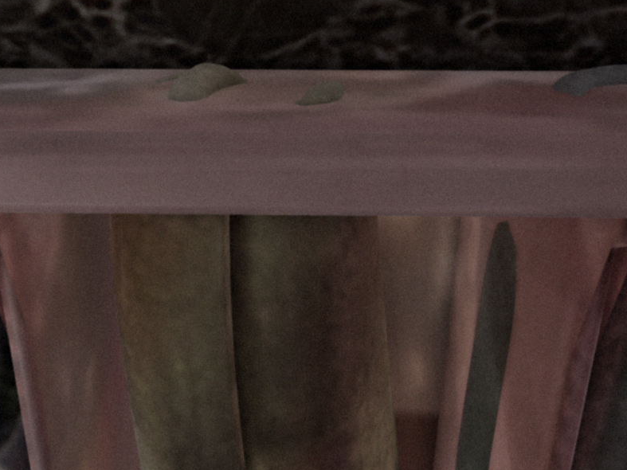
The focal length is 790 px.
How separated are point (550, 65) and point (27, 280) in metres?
0.098

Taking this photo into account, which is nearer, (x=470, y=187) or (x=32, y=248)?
(x=470, y=187)

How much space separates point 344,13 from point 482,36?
0.079ft

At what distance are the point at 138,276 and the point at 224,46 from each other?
62 mm

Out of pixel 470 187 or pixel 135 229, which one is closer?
pixel 470 187

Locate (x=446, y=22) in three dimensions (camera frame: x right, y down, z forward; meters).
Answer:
(0.023, -0.036, 0.137)

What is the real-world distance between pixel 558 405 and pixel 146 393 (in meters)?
0.048

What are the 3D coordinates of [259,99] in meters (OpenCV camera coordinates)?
(-0.007, -0.017, 0.101)

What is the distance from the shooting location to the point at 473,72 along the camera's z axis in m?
0.133

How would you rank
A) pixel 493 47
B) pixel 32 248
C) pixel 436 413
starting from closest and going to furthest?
pixel 32 248 → pixel 493 47 → pixel 436 413

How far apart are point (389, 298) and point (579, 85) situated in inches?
2.31

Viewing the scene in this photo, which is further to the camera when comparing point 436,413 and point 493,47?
point 436,413

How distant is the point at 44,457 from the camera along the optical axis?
0.088 m

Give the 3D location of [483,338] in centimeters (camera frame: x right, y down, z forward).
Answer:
(2.6, 1.6, 12.2)

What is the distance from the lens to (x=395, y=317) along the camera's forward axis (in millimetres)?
156

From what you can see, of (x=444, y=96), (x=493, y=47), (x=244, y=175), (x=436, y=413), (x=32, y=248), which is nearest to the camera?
(x=244, y=175)

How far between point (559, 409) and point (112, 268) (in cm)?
5.4

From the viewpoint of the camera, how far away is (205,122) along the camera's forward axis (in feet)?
0.276

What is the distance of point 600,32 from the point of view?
0.451 ft

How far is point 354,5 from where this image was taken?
0.444 ft

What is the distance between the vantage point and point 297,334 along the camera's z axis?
93mm

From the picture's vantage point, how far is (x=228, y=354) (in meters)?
0.089

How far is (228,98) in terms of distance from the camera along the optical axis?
0.101 meters
